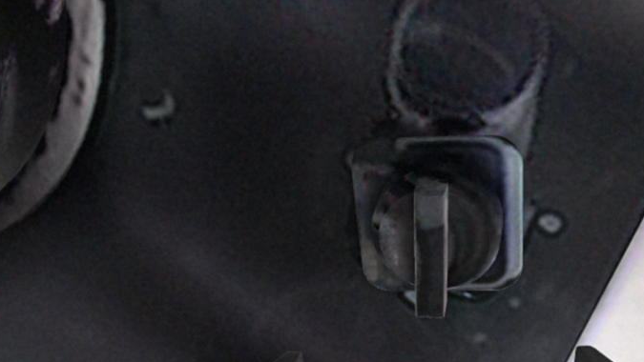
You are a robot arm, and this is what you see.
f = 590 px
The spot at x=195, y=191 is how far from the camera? The depth is 20 cm.
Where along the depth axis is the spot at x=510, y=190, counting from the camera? The depth is 17 cm.
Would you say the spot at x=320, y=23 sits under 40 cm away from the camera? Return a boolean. true
